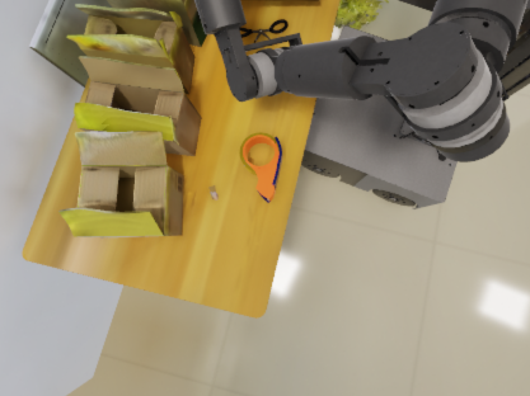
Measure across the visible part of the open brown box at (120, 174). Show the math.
Real size ≈ 21.6 cm
Endpoints: (120, 132), (122, 237)
Size in the image = √((122 - 120)² + (237 - 132)²) = 105 px
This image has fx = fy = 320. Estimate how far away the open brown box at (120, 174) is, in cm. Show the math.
Distance = focal length × real size / size in the image = 320 × 21.6 / 105 = 65.8 cm
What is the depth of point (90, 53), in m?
0.693
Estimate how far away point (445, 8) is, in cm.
34.5
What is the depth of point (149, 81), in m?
0.667
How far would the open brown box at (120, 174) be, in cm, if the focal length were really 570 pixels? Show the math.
Distance = focal length × real size / size in the image = 570 × 21.6 / 105 = 117.3 cm
